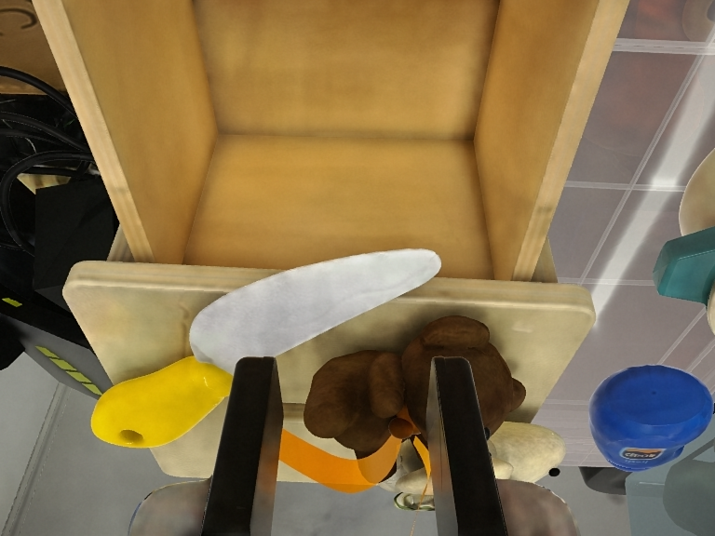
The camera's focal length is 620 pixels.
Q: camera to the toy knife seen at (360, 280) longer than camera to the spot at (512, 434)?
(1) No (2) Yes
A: (1) No
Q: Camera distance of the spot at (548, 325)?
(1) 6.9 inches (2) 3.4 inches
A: (1) 6.9 inches
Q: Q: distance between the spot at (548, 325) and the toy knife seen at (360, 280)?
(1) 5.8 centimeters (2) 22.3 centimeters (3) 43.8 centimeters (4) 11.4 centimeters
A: (1) 5.8 centimeters
